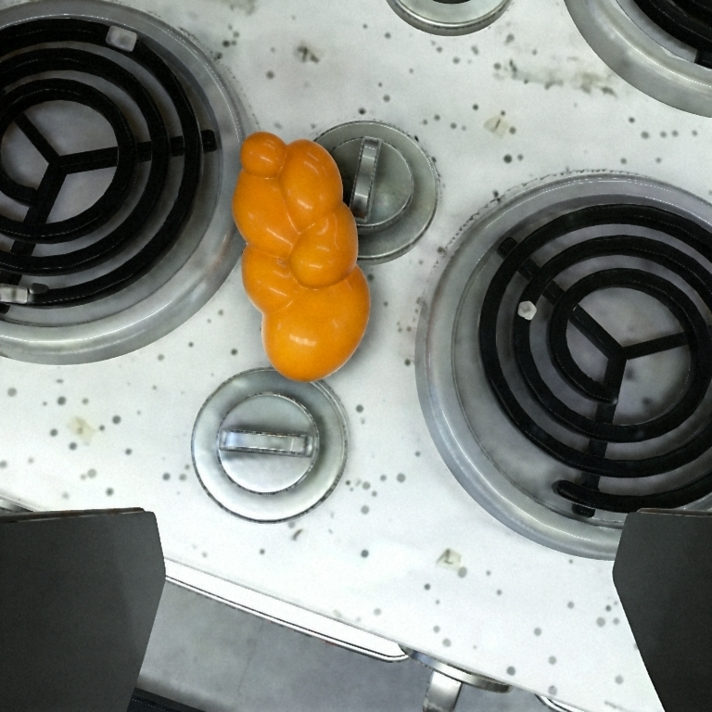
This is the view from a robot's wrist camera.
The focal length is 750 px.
Could you estimate how far the hob knob seen at column 252, row 444 is from the camera? 23.4 cm
What's the z-distance of the orange lumpy toy seen at column 286, row 233 from the camera? 23.8 cm
Estimate the real-world distance between the hob knob seen at column 252, row 444 and the orange lumpy toy seen at column 286, row 233. 6.8 cm
How far is the spot at column 458, row 272 from me, looking through this camera? 25.3 cm
Quick one: depth of the spot at column 137, row 93? 25.4 cm
Please tell me the depth of the spot at column 28, row 365 as seen from the camera. 25.9 cm
